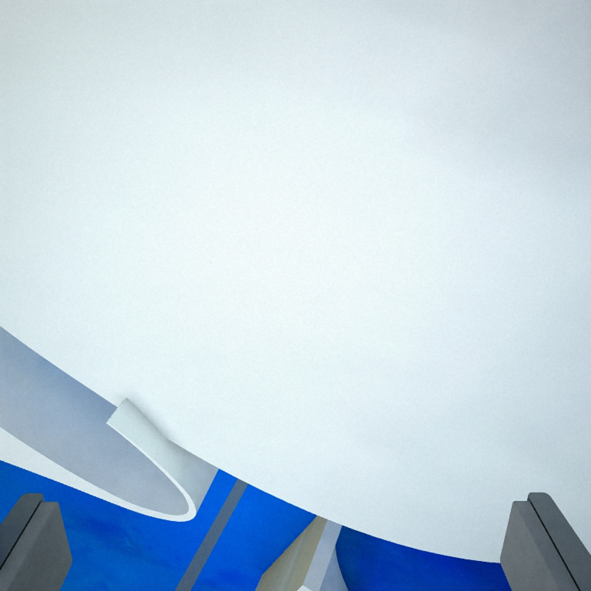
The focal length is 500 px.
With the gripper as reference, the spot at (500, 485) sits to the right.
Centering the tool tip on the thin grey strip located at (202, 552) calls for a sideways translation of 2.7 inches left.
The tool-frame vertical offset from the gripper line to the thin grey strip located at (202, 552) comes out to 9.7 inches down.
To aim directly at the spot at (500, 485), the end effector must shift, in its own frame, down.
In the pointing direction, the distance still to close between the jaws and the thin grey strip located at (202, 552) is 7.9 inches.
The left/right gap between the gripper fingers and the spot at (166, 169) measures 2.7 inches left.
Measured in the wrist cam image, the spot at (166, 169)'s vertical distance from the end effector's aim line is 1.6 inches up.
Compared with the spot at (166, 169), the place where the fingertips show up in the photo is lower.
